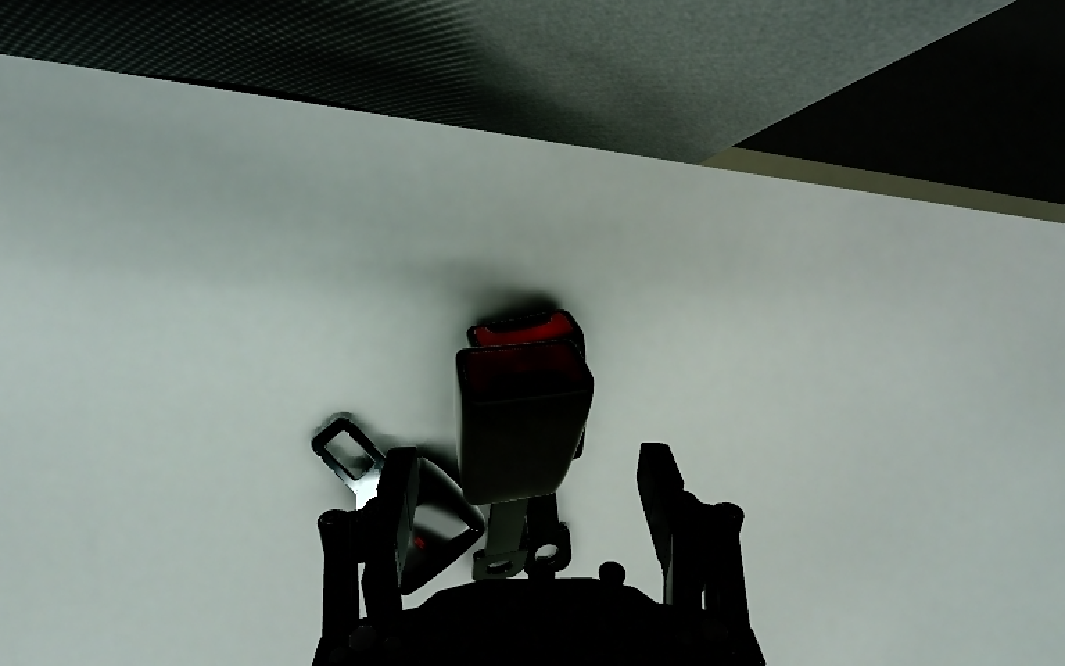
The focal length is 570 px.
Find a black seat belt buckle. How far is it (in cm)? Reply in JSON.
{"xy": [517, 453], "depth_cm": 22.3}
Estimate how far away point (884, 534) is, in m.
0.39
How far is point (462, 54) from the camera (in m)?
0.26
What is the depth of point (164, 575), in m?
0.27
